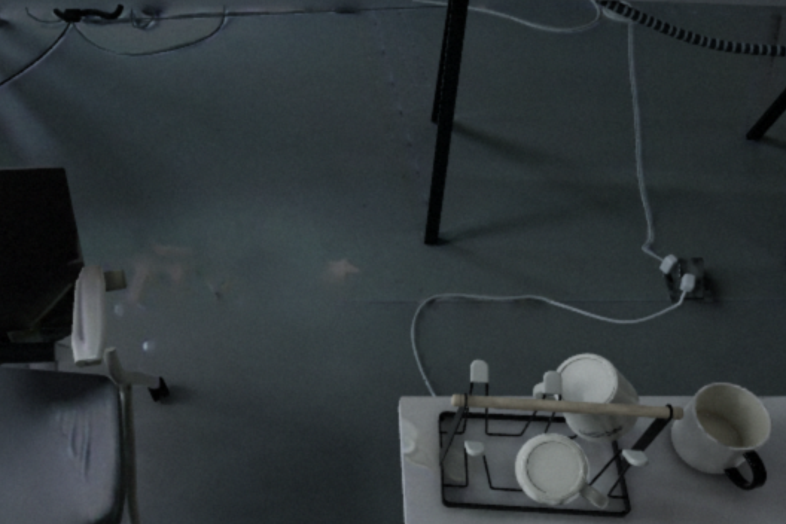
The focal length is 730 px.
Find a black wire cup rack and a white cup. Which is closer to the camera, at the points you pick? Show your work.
Black wire cup rack: at (633, 454), depth ≈ 73.0 cm
White cup: at (734, 425), depth ≈ 90.1 cm
Depths: 73.0 < 90.1
Answer: black wire cup rack
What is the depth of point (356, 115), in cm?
236.6
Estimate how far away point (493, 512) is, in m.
0.858
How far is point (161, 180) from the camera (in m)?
2.215
